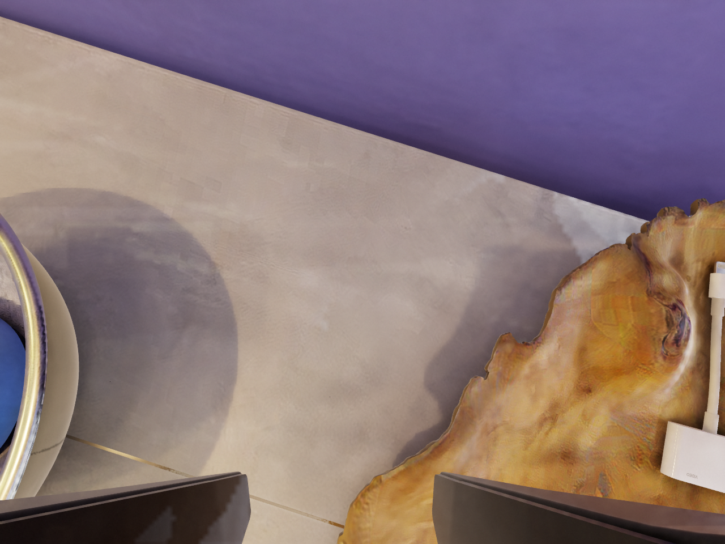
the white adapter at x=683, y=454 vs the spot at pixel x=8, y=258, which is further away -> the white adapter at x=683, y=454
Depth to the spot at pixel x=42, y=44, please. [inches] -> 9.2 inches
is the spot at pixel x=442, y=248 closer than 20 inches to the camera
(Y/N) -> Y
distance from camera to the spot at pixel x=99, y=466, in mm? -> 177 millimeters
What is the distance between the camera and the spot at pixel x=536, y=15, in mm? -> 157 millimeters
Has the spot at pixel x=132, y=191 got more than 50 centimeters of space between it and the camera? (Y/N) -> N
